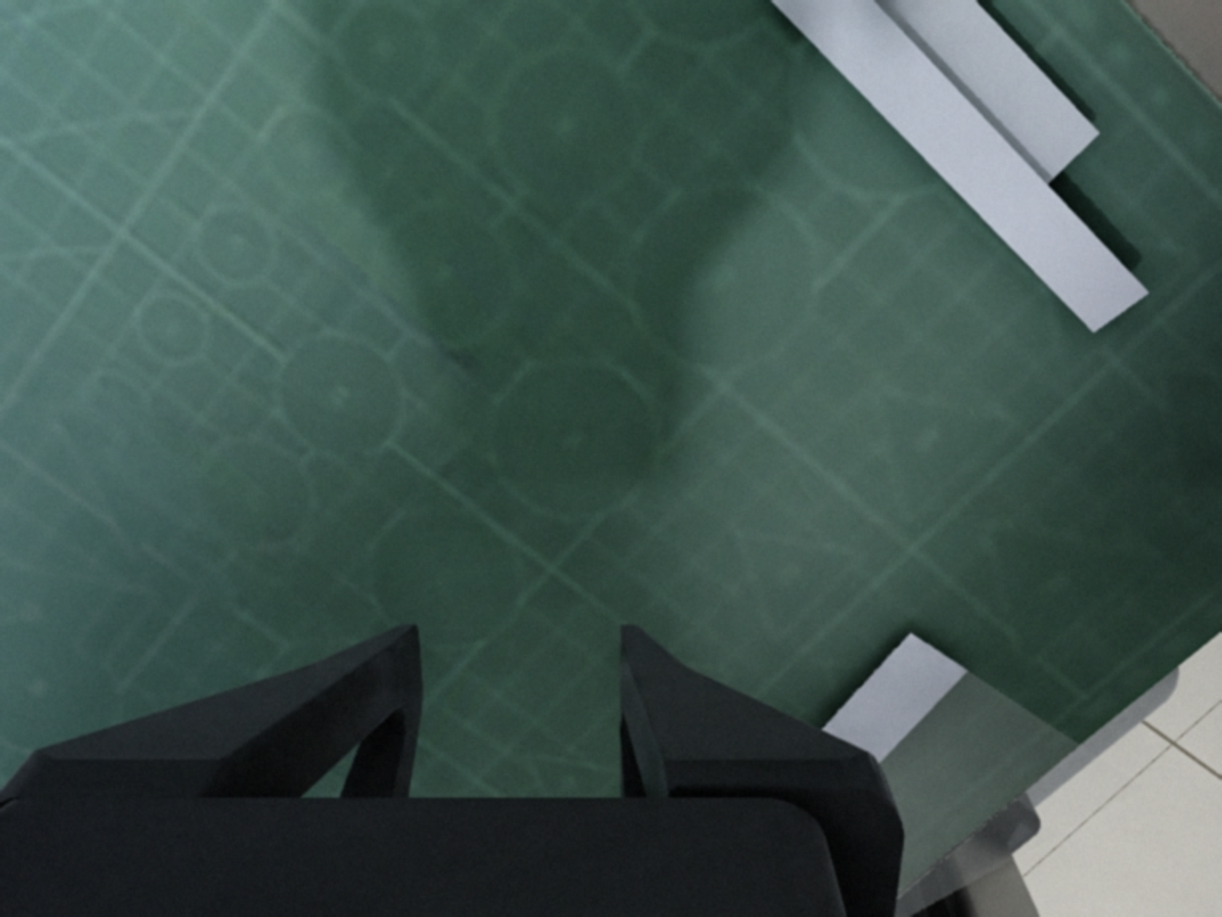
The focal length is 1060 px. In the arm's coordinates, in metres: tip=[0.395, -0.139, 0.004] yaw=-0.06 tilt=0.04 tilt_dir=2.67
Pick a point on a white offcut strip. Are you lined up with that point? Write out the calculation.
White offcut strip: pixel (1020, 215)
Going straight down, the gripper lands at: (545, 544)
Offset right in the image ≈ 0.082 m
Offset up in the image ≈ 0.064 m
Image right, in the arm's axes = (cos(yaw), sin(yaw)) = (cos(-0.06), sin(-0.06)) = (0.998, -0.060)
Image up, in the arm's axes = (-sin(yaw), cos(yaw)) = (0.060, 0.998)
Move = offset right × image right + offset up × image up = 0.082 × (0.998, -0.060) + 0.064 × (0.060, 0.998) = (0.086, 0.059) m
New position = tip + move = (0.395, -0.139) + (0.086, 0.059) = (0.481, -0.080) m
Distance to move = √(0.086² + 0.059²) = 0.104 m
Lined up (within 0.02 m)? 0.104 ≥ 0.02, so no
